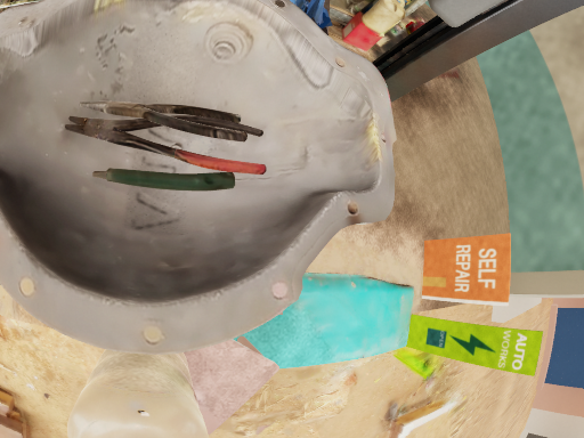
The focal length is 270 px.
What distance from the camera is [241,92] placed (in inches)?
8.71

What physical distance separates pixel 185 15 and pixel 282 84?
11.0 centimetres

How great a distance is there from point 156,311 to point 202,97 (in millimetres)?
187

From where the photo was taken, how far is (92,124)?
162mm

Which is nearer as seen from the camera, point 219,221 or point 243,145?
point 219,221

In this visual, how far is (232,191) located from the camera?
22.2 centimetres

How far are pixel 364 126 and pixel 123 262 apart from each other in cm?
20.4

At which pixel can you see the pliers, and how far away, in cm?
[138, 111], 17.4 cm

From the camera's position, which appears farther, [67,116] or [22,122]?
[67,116]

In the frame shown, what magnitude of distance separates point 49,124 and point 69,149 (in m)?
0.028

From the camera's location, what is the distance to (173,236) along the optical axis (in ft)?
0.604

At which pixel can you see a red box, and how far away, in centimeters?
[361,33], 125.1 centimeters

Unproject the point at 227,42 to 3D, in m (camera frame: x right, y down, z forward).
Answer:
(-0.055, -0.149, 0.192)

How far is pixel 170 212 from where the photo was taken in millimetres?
205

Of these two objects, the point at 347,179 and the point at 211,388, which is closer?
the point at 347,179

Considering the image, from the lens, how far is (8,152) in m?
0.110

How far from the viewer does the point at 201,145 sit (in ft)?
0.750

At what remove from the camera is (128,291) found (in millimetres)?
128

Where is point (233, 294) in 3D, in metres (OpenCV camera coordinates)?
(-0.032, 0.041, 0.139)
